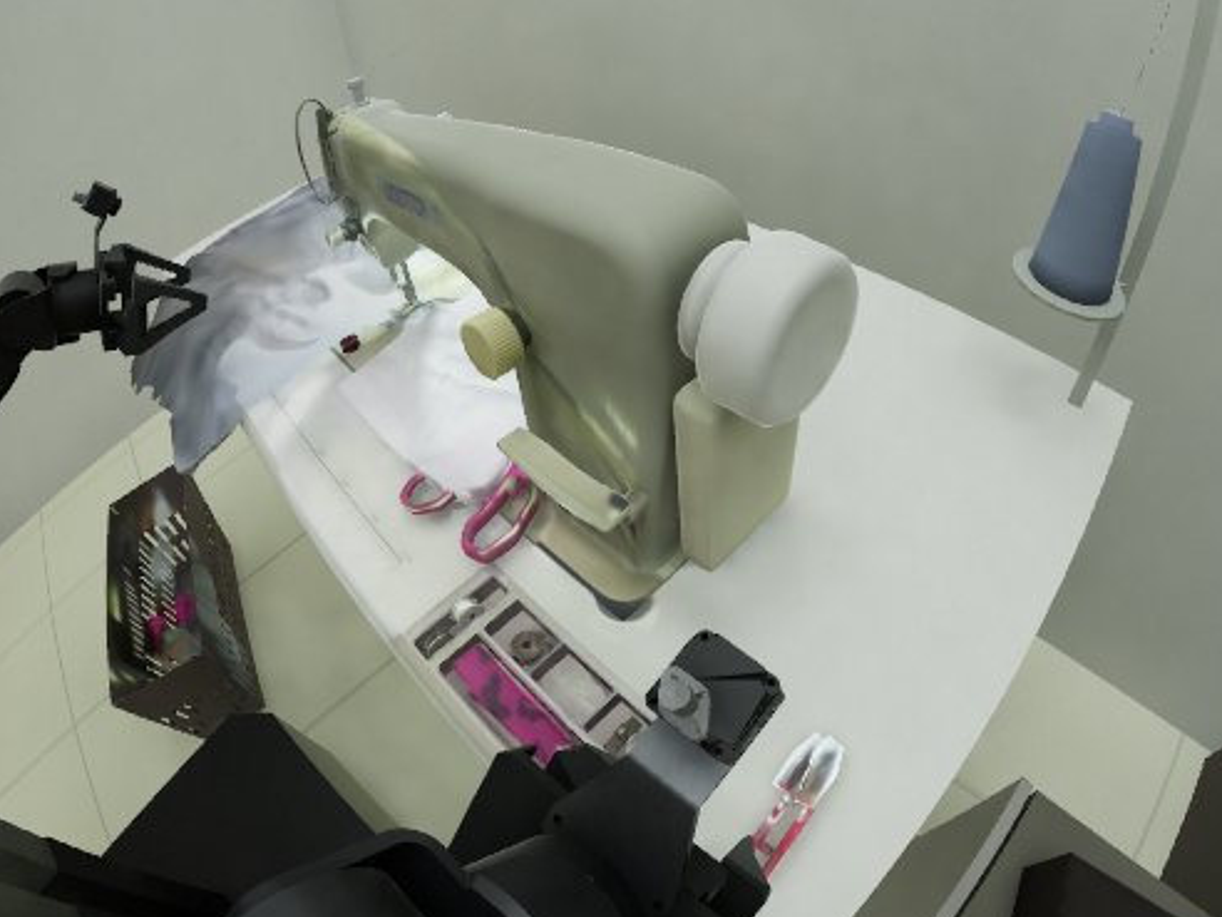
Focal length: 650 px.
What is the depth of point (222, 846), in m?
0.692
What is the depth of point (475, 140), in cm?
34.6
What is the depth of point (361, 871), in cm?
11.6
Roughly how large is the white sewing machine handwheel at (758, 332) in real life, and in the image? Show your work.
Physical size ≈ 7.8 cm
Opposite edges: (722, 406), (806, 237)
Apparent size = √((806 − 722)² + (406 − 237)²) = 189 px
